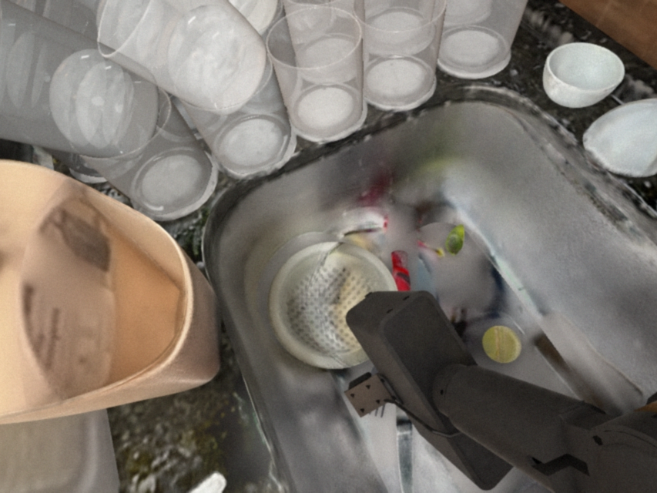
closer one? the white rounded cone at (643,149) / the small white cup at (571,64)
The white rounded cone

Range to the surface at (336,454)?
Approximately 384 mm

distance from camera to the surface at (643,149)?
Approximately 280 mm

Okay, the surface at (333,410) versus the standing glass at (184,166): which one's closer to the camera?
The standing glass at (184,166)

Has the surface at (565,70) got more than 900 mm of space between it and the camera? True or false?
False

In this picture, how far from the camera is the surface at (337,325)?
Approximately 454 mm

